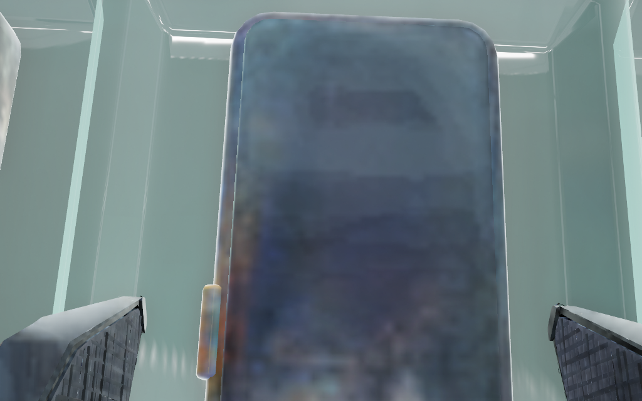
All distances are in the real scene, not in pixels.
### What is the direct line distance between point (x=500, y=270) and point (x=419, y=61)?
3.7 centimetres

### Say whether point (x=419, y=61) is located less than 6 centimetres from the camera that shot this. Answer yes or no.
no

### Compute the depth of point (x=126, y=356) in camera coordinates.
9.7 centimetres

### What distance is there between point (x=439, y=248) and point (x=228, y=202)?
3.4 centimetres

